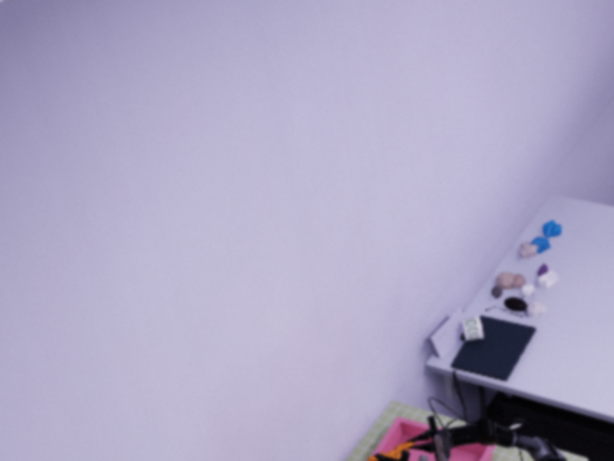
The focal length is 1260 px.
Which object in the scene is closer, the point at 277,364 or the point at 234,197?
the point at 234,197

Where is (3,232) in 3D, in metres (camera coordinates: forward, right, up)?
(2.862, -0.679, -0.006)

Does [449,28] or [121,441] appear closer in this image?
[121,441]

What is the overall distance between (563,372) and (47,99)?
2.48m

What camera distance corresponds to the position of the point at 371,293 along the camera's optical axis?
4.37 meters

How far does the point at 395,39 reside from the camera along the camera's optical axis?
13.567 ft

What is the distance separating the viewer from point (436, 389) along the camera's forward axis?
16.391 feet

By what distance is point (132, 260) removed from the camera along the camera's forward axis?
3.25 metres

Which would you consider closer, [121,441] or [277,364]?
[121,441]

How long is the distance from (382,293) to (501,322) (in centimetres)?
69.2

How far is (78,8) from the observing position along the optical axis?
2909mm

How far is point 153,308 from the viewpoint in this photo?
3.37 metres

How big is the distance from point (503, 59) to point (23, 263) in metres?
2.50

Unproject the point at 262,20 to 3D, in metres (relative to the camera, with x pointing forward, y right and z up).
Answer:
(3.505, -0.123, 0.578)

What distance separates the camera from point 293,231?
3.86m

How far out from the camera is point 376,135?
416.6cm

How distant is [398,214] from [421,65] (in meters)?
0.52

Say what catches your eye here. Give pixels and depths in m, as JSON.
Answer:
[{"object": "laptop", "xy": [492, 351], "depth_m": 4.774}]
